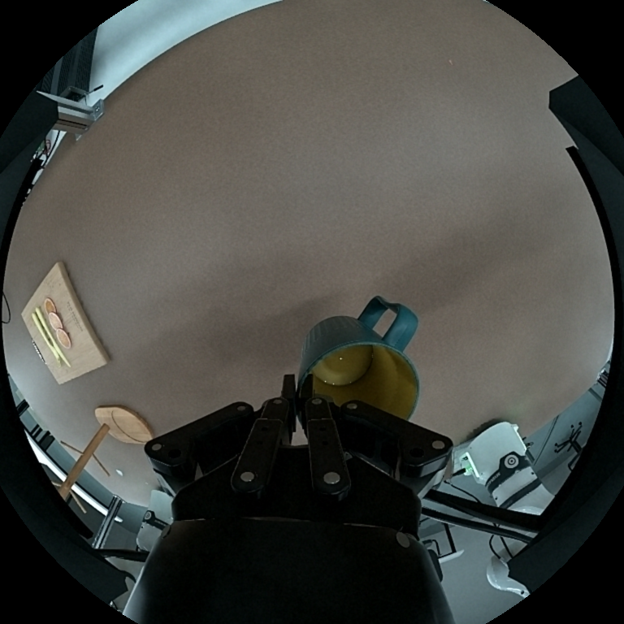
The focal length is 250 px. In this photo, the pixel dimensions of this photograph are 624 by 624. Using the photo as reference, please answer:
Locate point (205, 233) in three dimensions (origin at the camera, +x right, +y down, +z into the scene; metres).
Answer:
(-0.147, -0.108, 0.306)

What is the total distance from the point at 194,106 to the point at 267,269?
271 millimetres

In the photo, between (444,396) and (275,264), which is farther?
(444,396)

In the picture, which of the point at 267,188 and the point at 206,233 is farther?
the point at 206,233

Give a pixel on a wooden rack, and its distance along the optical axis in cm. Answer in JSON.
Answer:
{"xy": [141, 432], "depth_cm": 46.5}

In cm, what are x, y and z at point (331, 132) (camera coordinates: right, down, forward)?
(2.4, -22.9, 25.6)

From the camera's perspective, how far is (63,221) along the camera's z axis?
277 mm

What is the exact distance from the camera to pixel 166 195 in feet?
0.923

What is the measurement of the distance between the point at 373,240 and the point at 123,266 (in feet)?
1.296

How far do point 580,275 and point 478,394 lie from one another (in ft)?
1.266

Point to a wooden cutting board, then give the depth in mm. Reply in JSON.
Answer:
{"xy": [88, 354], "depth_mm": 368}

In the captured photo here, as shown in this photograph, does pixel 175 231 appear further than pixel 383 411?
Yes

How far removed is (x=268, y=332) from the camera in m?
0.364

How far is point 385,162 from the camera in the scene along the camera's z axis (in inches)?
10.65

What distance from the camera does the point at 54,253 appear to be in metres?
0.299

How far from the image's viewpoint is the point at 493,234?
30.1 centimetres

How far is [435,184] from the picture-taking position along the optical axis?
0.914ft

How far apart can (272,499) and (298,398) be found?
0.084 m

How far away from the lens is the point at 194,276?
32.9 centimetres
